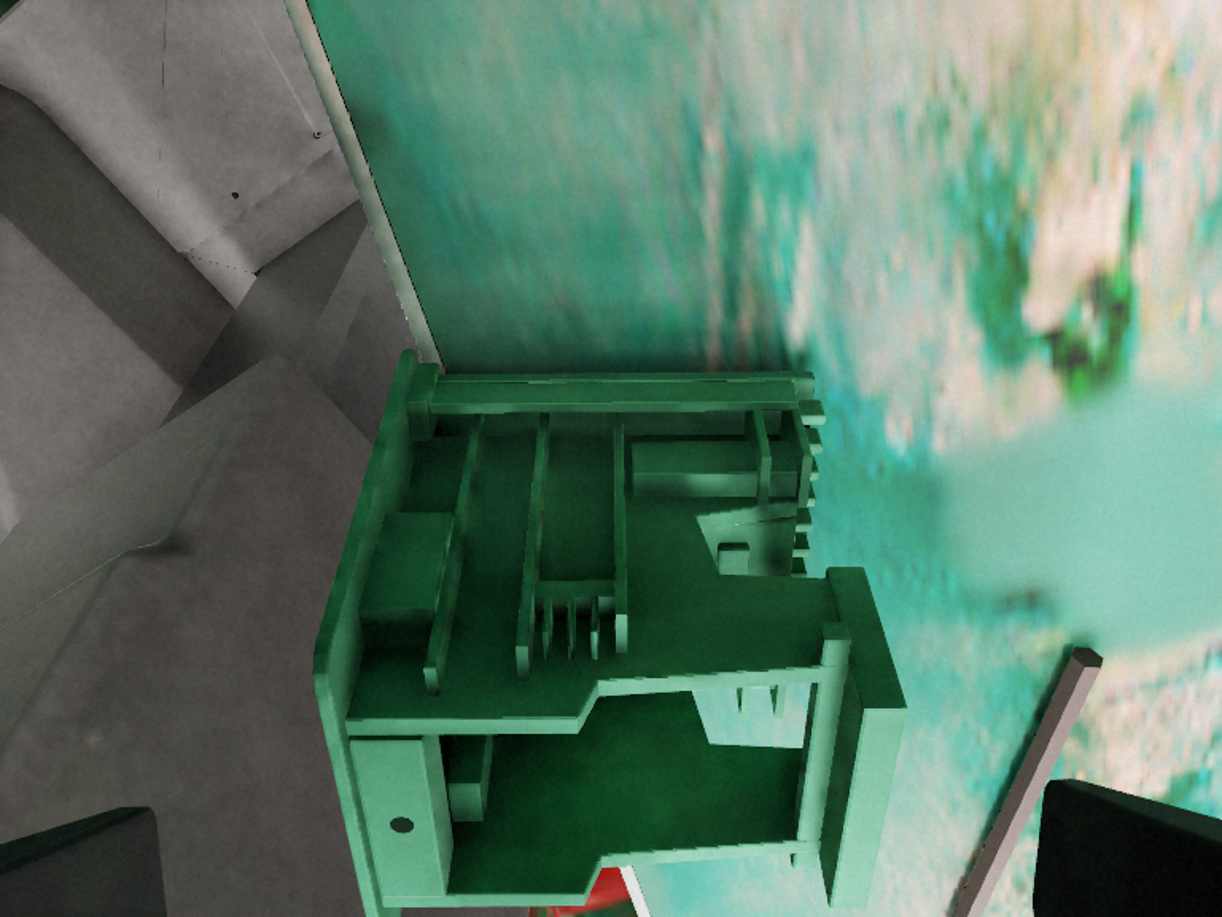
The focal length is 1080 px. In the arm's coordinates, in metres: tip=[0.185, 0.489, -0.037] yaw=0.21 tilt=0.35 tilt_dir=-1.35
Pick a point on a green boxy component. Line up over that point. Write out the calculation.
Green boxy component: at (471, 680)
Going straight down, the gripper lands at: (598, 543)
Error right in the image: about -0.012 m
Error up in the image: about 0.006 m (as if seen from straight overhead; perspective puts the point's pixel below the landing spot)
Image right, in the arm's axes = (cos(yaw), sin(yaw)) = (cos(0.21), sin(0.21)) = (0.978, 0.208)
Image up, in the arm's axes = (-sin(yaw), cos(yaw)) = (-0.208, 0.978)
Move = error right * image right + error up * image up = -0.012 * (0.978, 0.208) + 0.006 * (-0.208, 0.978) = (-0.013, 0.003) m
Target = tip + move = (0.185, 0.489) + (-0.013, 0.003) = (0.172, 0.492) m
Distance to move = sqrt((-0.013)^2 + 0.003^2) = 0.013 m
Already lined up (within 0.02 m)? 0.013 < 0.02, so yes
